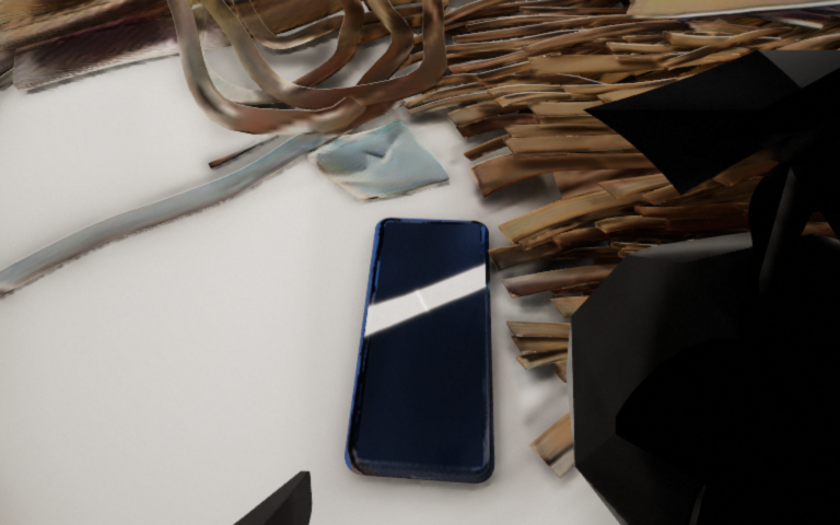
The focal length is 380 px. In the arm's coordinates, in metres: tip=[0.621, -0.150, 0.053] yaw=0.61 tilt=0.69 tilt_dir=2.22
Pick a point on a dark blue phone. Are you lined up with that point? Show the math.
Dark blue phone: pixel (438, 271)
Spot straight below the gripper: (455, 477)
Error right in the picture: about -0.006 m
Error up in the picture: about 0.122 m
Picture right, in the arm's axes = (cos(yaw), sin(yaw)) = (cos(0.61), sin(0.61)) = (0.820, 0.573)
Picture up, in the arm's axes = (-sin(yaw), cos(yaw)) = (-0.573, 0.820)
Move = error right * picture right + error up * picture up = -0.006 * (0.820, 0.573) + 0.122 * (-0.573, 0.820) = (-0.075, 0.097) m
Goal = tip + move = (0.621, -0.150) + (-0.075, 0.097) = (0.546, -0.053) m
Length of the move = sqrt((-0.075)^2 + 0.097^2) = 0.123 m
Lined up (within 0.02 m)? 0.123 >= 0.02, so no
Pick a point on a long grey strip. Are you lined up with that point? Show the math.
Long grey strip: pixel (18, 272)
Spot straight below the gripper: (455, 477)
Error right in the picture: about -0.314 m
Error up in the picture: about 0.130 m
Picture right, in the arm's axes = (cos(yaw), sin(yaw)) = (cos(0.61), sin(0.61)) = (0.820, 0.573)
Picture up, in the arm's axes = (-sin(yaw), cos(yaw)) = (-0.573, 0.820)
Move = error right * picture right + error up * picture up = -0.314 * (0.820, 0.573) + 0.130 * (-0.573, 0.820) = (-0.332, -0.073) m
Goal = tip + move = (0.621, -0.150) + (-0.332, -0.073) = (0.289, -0.223) m
Length of the move = sqrt((-0.332)^2 + (-0.073)^2) = 0.340 m
Lined up (within 0.02 m)? 0.340 >= 0.02, so no
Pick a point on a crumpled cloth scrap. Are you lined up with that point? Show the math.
Crumpled cloth scrap: pixel (365, 156)
Spot straight below the gripper: (455, 477)
Error right in the picture: about -0.064 m
Error up in the picture: about 0.234 m
Picture right, in the arm's axes = (cos(yaw), sin(yaw)) = (cos(0.61), sin(0.61)) = (0.820, 0.573)
Picture up, in the arm's axes = (-sin(yaw), cos(yaw)) = (-0.573, 0.820)
Move = error right * picture right + error up * picture up = -0.064 * (0.820, 0.573) + 0.234 * (-0.573, 0.820) = (-0.187, 0.155) m
Goal = tip + move = (0.621, -0.150) + (-0.187, 0.155) = (0.434, 0.005) m
Length of the move = sqrt((-0.187)^2 + 0.155^2) = 0.243 m
Lined up (within 0.02 m)? 0.243 >= 0.02, so no
